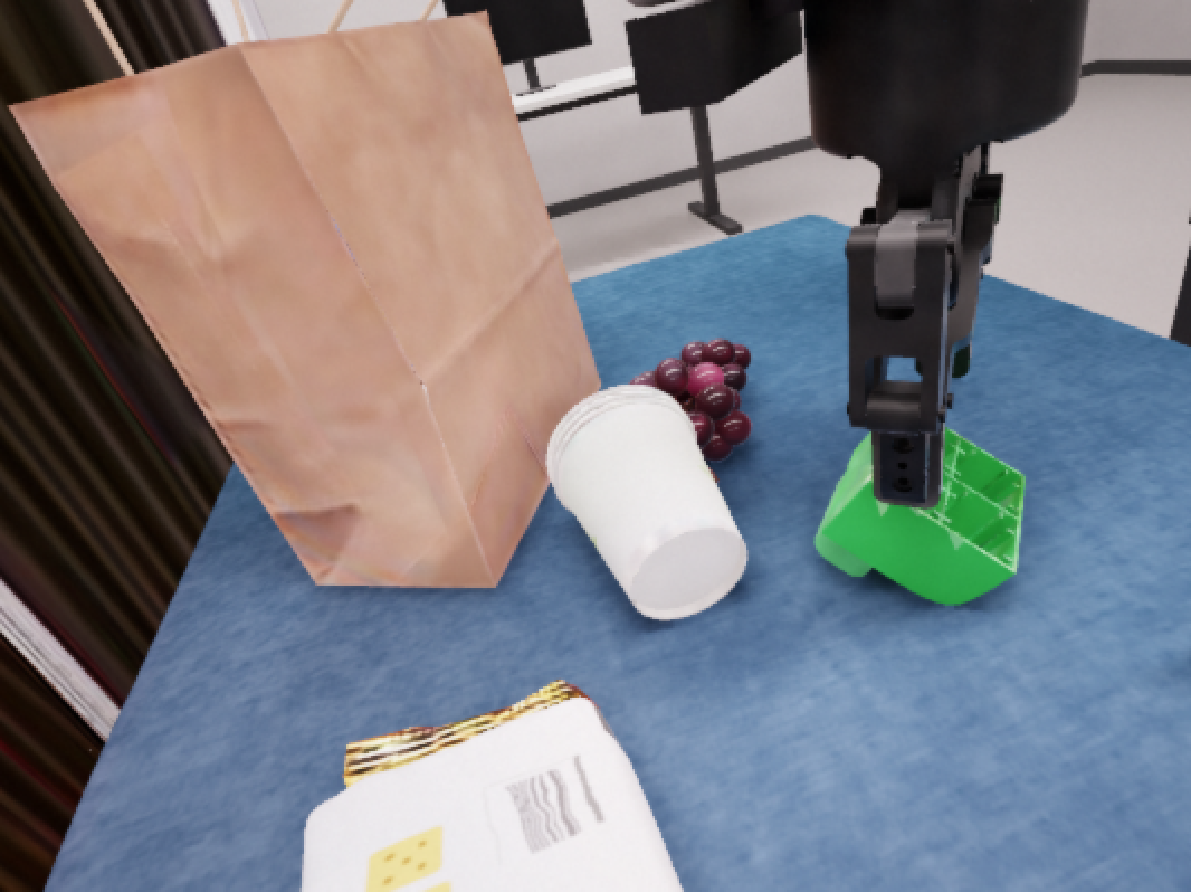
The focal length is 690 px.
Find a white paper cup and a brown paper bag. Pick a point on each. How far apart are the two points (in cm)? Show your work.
White paper cup: at (608, 454), depth ≈ 30.4 cm
Brown paper bag: at (338, 459), depth ≈ 31.9 cm
Difference in the image plane ≈ 12.6 cm
Depth difference = 31.9 - 30.4 = 1.5 cm
Straight-line distance = √(difference in the image plane² + depth difference²) = √(12.6² + 1.5²) = 12.7 cm
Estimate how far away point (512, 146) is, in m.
0.41
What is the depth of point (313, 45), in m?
0.27
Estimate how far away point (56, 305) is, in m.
0.64
